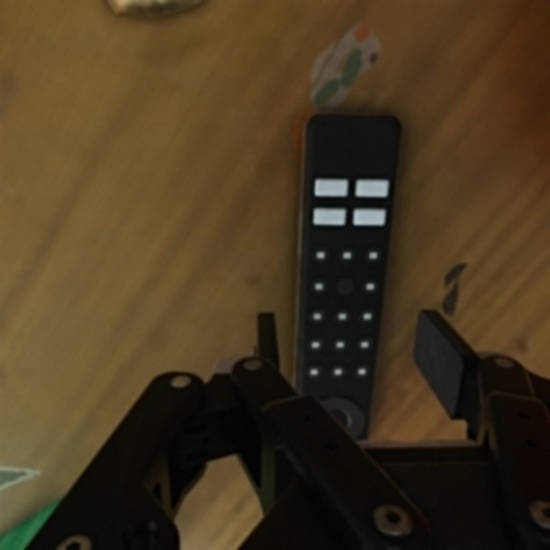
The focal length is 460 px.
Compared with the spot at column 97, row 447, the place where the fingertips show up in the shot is higher.
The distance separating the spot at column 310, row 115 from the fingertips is 77 millimeters.
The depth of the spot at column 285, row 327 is 193 millimeters.
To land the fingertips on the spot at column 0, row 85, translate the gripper 118 millimeters to the left, 85 millimeters up and 19 millimeters forward.
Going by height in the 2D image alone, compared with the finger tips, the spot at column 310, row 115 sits higher.
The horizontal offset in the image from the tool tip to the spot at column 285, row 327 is 20 millimeters to the left.
